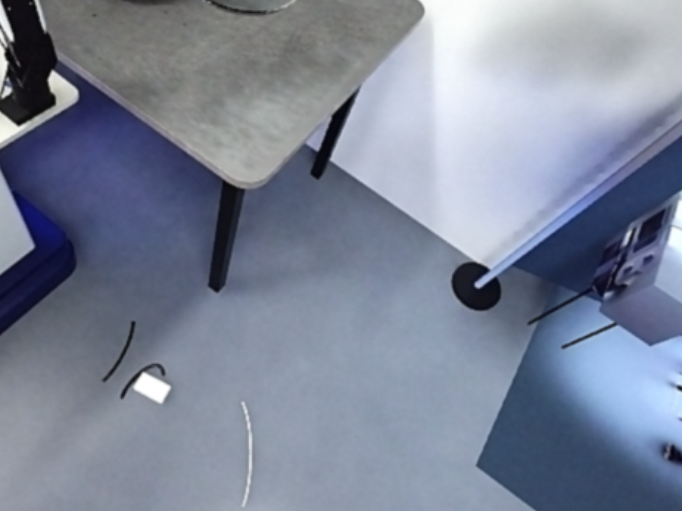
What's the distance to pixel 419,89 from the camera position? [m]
1.54 m

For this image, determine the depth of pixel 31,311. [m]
1.44 m

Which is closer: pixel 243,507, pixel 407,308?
pixel 243,507

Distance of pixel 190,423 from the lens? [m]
1.44 m

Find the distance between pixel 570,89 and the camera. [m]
1.32 m

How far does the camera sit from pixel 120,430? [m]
1.38 m

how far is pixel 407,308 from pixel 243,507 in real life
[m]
0.80 m

